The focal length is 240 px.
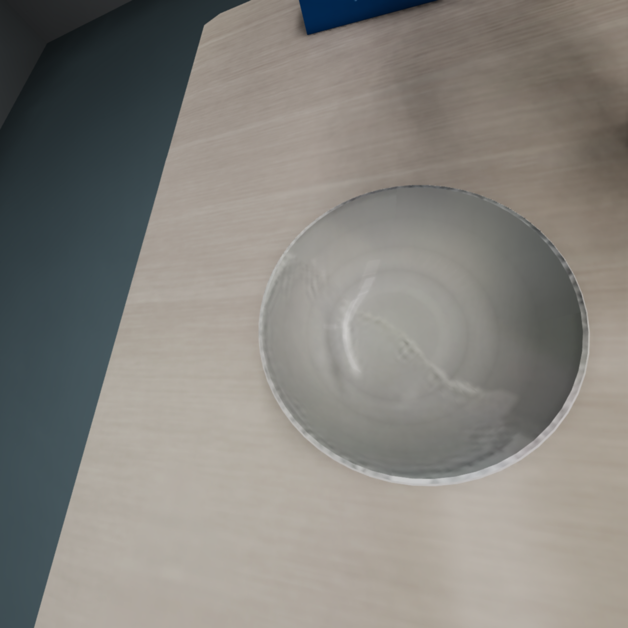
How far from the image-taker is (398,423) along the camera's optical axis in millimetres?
116

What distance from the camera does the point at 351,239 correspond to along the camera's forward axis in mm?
138

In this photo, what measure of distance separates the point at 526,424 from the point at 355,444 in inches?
2.41

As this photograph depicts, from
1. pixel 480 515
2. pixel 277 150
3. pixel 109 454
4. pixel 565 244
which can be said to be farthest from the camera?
pixel 277 150

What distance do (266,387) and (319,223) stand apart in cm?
10.7

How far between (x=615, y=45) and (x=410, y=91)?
133 mm

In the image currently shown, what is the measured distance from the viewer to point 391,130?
0.20m

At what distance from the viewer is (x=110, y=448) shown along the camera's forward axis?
0.575 ft

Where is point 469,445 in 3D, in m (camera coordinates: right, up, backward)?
(0.059, -0.050, -0.091)

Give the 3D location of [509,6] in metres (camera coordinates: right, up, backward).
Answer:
(0.165, 0.260, -0.203)

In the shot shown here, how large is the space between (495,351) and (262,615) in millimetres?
178

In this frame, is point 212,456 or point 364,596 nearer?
point 364,596

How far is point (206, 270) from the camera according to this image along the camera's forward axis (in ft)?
0.66

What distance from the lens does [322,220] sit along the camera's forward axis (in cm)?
12.4

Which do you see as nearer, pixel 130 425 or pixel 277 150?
pixel 130 425

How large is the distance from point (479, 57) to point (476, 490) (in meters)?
0.31

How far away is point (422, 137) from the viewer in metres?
0.19

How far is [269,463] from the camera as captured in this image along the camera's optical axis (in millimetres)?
144

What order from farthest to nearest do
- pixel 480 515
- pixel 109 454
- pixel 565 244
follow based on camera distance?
pixel 109 454, pixel 565 244, pixel 480 515

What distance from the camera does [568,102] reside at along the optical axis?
0.16m

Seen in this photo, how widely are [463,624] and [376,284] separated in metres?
0.16

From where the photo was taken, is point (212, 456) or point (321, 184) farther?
point (321, 184)

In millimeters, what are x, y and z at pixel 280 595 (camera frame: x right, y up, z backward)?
(-17, -146, -124)
